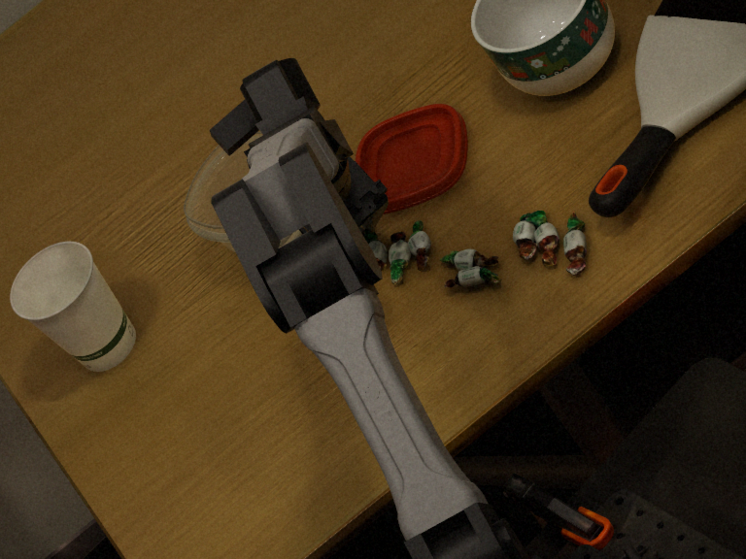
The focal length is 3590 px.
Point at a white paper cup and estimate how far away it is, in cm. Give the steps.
Pixel: (74, 287)
Opposite edges: (27, 261), (133, 344)
Span in the image = sqrt((133 - 27)^2 + (344 - 261)^2) = 135 px
Physical span ≈ 12.8 cm
Depth = focal length * physical span / span in the image = 3590 * 12.8 / 135 = 340.4 cm
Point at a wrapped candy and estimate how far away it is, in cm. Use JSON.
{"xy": [546, 241], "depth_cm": 321.5}
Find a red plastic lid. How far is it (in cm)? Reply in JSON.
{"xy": [391, 155], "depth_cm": 339.5}
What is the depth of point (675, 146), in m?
3.23
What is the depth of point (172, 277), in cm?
345.1
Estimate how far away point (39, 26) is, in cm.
379.9
